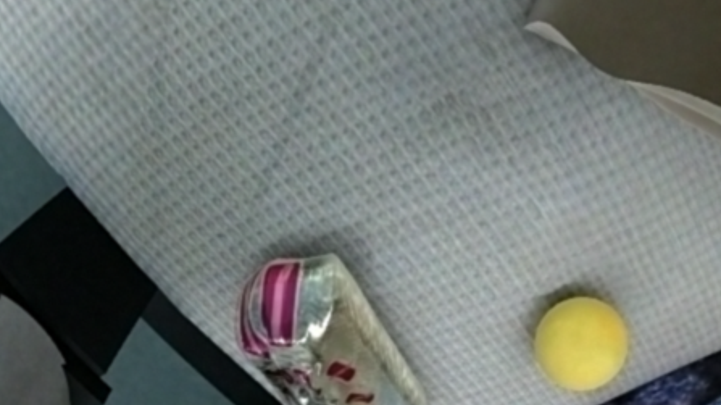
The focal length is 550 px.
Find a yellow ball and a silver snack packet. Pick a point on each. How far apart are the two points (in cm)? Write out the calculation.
Yellow ball: at (586, 354), depth ≈ 32.0 cm
Silver snack packet: at (326, 310), depth ≈ 29.4 cm
Offset across the image ≈ 15.6 cm
Depth offset = 32.0 − 29.4 = 2.6 cm
Total distance = √(offset across the image² + depth offset²) = √(15.6² + 2.6²) = 15.8 cm
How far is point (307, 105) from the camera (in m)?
0.30
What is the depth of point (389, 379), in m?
0.34
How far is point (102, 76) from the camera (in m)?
0.29
